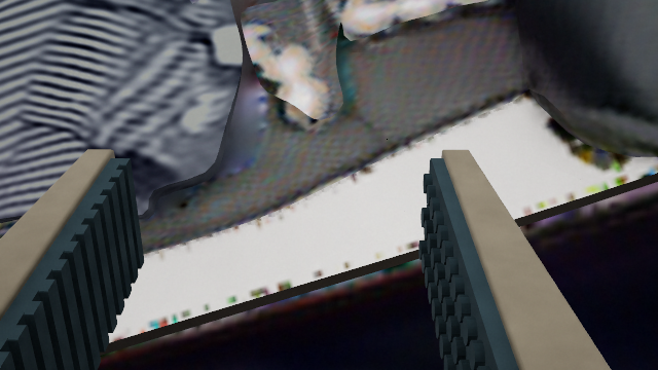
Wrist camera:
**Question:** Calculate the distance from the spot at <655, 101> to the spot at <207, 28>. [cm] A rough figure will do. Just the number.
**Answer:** 20

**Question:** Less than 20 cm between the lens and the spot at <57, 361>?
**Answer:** Yes

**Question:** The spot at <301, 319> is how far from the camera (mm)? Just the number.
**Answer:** 345

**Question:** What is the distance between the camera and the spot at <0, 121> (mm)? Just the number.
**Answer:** 303

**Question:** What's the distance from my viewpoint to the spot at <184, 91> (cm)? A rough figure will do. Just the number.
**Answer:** 31

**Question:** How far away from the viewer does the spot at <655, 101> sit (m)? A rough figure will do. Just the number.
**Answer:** 0.30

